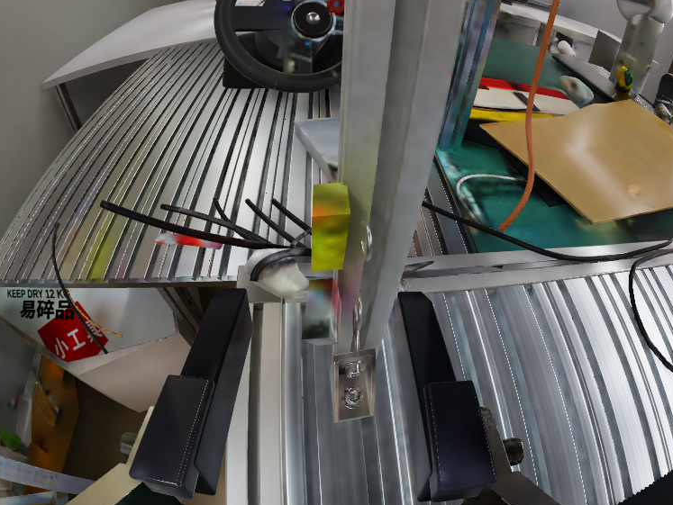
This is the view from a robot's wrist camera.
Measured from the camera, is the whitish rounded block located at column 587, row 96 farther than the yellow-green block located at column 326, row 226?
Yes.
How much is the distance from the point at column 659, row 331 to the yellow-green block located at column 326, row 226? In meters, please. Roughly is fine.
0.39 m.
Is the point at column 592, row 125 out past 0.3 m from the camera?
Yes.
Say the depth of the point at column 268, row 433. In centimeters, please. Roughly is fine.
21 cm.
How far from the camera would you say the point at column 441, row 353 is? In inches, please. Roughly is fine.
3 in.
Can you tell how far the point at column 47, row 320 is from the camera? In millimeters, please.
695 mm.
